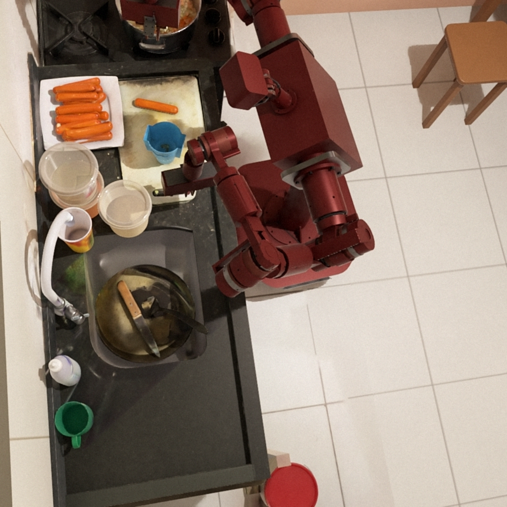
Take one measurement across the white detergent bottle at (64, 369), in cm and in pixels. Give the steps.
True size ~ 6.5 cm
Edge pixels: (57, 381), (72, 359)
Size in pixels = sqrt((72 - 57)**2 + (381 - 359)**2) = 27 px
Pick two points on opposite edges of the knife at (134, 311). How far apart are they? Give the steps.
True size ~ 24.1 cm
Edge pixels: (119, 281), (157, 356)
Size in pixels = sqrt((157 - 119)**2 + (356 - 281)**2) = 84 px
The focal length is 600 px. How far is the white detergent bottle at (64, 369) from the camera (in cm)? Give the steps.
Depth = focal length * true size / size in pixels = 600 * 6.5 / 27 = 144.4 cm
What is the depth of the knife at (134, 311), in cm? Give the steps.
Depth = focal length * true size / size in pixels = 600 * 24.1 / 84 = 172.1 cm
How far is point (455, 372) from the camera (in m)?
2.699
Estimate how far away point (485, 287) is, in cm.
283.0
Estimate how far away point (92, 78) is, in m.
1.710
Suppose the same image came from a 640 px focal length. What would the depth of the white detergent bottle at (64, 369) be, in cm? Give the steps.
Depth = focal length * true size / size in pixels = 640 * 6.5 / 27 = 154.1 cm
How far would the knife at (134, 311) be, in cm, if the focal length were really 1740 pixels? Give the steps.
Depth = focal length * true size / size in pixels = 1740 * 24.1 / 84 = 499.2 cm
